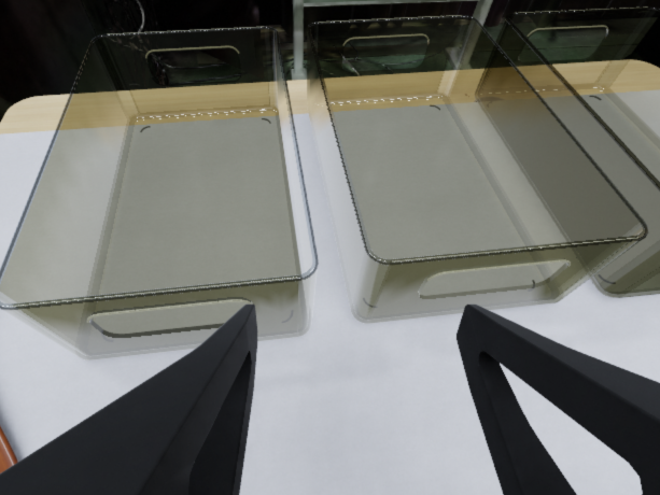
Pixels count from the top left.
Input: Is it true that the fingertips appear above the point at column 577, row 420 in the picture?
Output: yep
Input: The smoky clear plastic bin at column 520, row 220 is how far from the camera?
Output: 28.3 cm
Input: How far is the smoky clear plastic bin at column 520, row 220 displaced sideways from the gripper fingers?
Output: right: 15.3 cm
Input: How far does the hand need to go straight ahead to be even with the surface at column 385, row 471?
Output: 1.7 cm
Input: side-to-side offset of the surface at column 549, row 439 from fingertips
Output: right: 12.3 cm
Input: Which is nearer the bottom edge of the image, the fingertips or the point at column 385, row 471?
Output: the point at column 385, row 471
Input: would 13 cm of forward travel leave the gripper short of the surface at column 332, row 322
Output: nope
